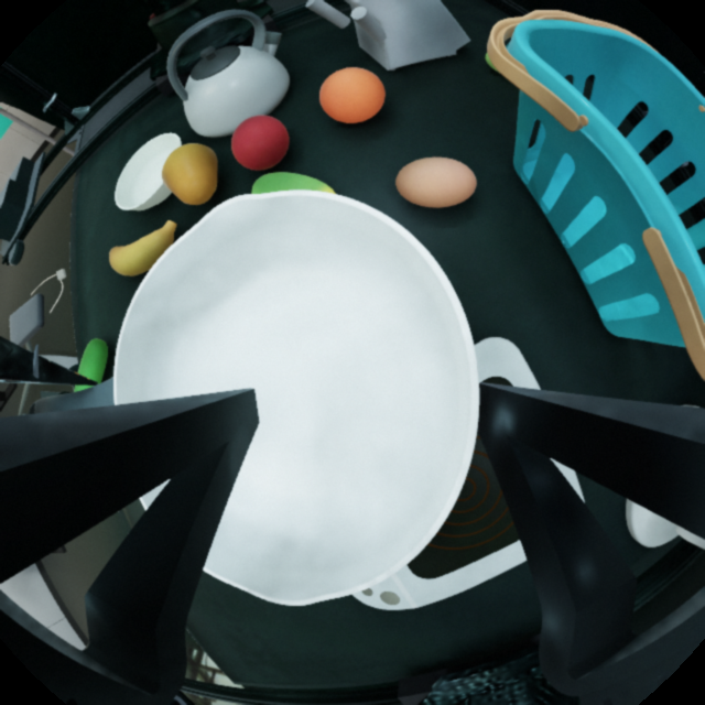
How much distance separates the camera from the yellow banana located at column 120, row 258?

The camera is 9.3 inches from the yellow banana located at column 120, row 258.

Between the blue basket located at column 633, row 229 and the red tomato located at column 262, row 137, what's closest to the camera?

The blue basket, it seems.

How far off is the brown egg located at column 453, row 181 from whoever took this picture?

The camera is 7.4 inches from the brown egg located at column 453, row 181.

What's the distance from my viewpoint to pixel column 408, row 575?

6.9 inches or so.

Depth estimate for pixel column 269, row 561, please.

Estimated at 3.2 inches.

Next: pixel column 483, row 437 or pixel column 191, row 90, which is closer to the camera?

The closer one is pixel column 483, row 437.

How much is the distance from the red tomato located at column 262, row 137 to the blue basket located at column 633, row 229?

Somewhere around 10.5 inches.

